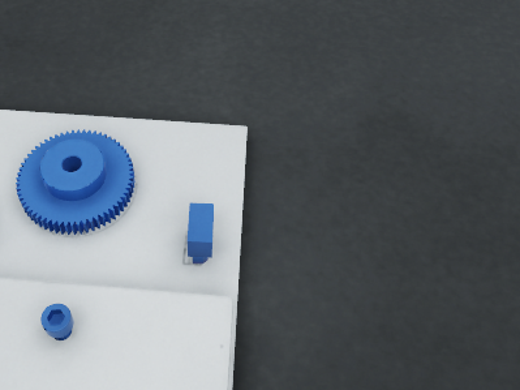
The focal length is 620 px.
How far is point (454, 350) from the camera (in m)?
0.29
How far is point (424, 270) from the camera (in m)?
0.32
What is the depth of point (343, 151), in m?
0.36
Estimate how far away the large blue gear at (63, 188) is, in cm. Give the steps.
Physical span ≈ 6.1 cm
Edge pixels: (23, 208), (128, 156)
Span in the image = sqrt((128 - 23)^2 + (208 - 156)^2) = 117 px
Depth = focal length * physical span / span in the image = 620 * 6.1 / 117 = 32.3 cm
